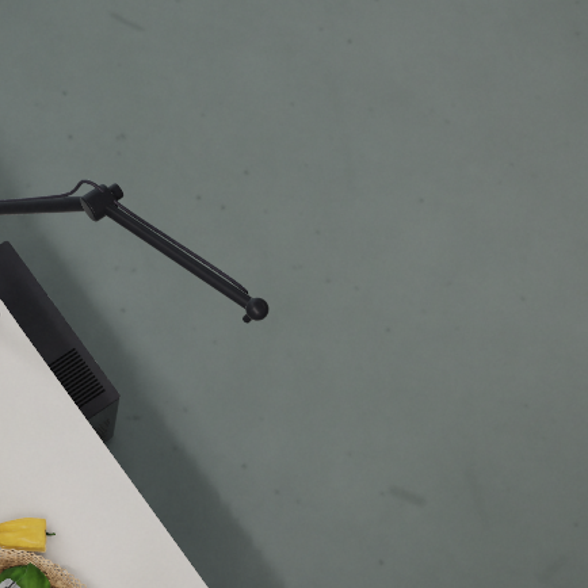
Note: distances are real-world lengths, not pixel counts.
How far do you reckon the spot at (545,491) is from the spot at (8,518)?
~4.8 ft
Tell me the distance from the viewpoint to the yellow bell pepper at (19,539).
~10.8 ft
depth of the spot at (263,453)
~13.8 ft
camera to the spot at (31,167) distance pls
~14.2 ft
